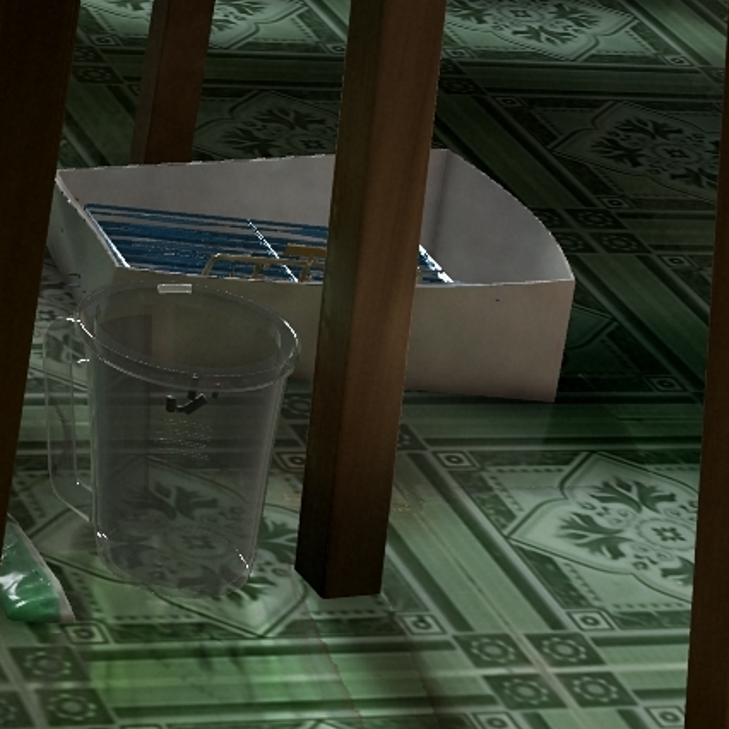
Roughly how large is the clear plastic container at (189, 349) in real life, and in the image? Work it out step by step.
True span ≈ 18.5 cm
Edge pixels: (119, 579), (187, 280)
Apparent span = sqrt((187 - 119)^2 + (579 - 280)^2) = 307 px
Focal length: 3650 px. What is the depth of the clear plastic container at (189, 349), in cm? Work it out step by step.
Depth = focal length * true span / apparent span = 3650 * 18.5 / 307 = 220.0 cm
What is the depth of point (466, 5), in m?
3.238
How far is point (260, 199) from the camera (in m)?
2.619
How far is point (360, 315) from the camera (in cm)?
208.7
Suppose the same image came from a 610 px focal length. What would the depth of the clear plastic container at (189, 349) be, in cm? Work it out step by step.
Depth = focal length * true span / apparent span = 610 * 18.5 / 307 = 36.8 cm
